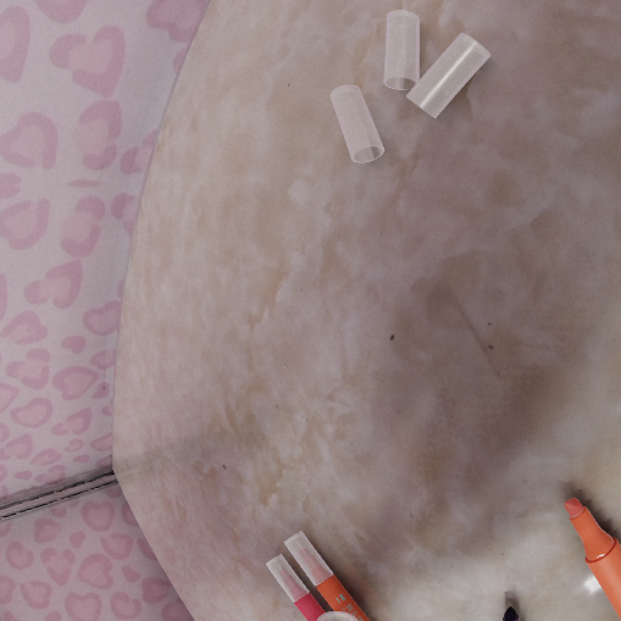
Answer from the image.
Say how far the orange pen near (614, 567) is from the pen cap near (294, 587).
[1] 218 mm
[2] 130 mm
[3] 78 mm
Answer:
[1]
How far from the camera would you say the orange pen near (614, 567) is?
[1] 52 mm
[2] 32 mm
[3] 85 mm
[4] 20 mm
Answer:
[3]
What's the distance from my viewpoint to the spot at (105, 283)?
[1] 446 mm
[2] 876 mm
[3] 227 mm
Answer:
[1]
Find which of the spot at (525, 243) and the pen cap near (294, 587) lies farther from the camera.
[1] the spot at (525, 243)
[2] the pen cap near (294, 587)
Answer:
[2]
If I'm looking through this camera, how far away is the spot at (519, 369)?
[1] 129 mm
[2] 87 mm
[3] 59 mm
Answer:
[1]
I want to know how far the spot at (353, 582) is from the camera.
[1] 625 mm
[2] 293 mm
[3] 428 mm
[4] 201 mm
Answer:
[4]
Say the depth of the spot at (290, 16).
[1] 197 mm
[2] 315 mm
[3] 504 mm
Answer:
[1]
